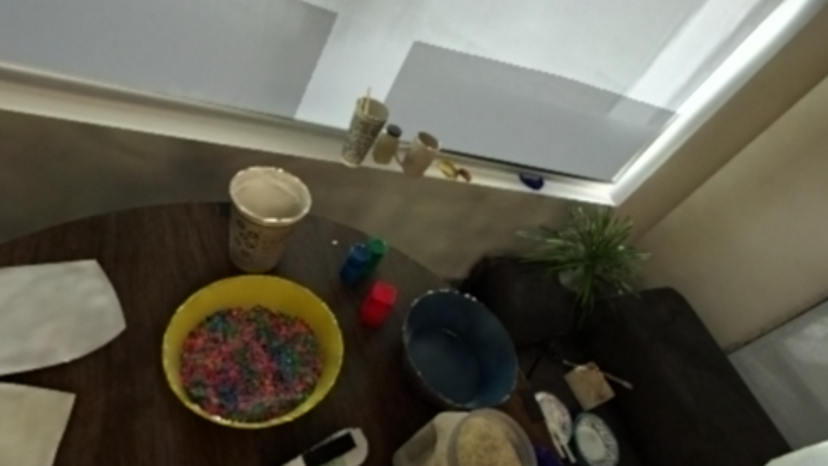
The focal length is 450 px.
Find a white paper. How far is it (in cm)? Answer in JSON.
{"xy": [78, 322], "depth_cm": 46.3}
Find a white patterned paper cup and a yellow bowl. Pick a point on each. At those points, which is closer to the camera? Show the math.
White patterned paper cup: pixel (278, 196), depth ≈ 59.2 cm
Yellow bowl: pixel (222, 295), depth ≈ 50.3 cm
Comparison: 50.3 < 59.2
Answer: yellow bowl
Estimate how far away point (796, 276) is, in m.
1.561
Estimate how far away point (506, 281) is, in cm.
163.1
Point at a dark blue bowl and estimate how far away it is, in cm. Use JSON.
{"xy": [448, 343], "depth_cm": 66.4}
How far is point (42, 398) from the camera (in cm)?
40.5
